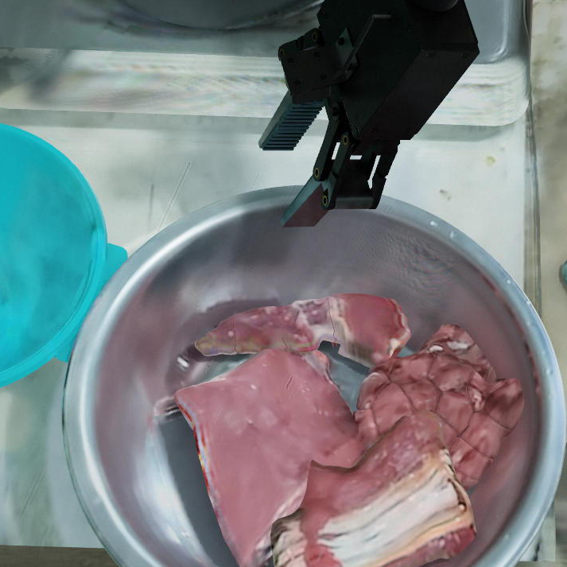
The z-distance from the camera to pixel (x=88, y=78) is 1.6 meters.
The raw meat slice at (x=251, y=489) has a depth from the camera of 1.5 meters.
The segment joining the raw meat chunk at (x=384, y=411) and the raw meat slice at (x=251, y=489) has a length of 0.1 meters.
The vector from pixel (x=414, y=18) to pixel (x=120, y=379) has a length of 0.3 meters.
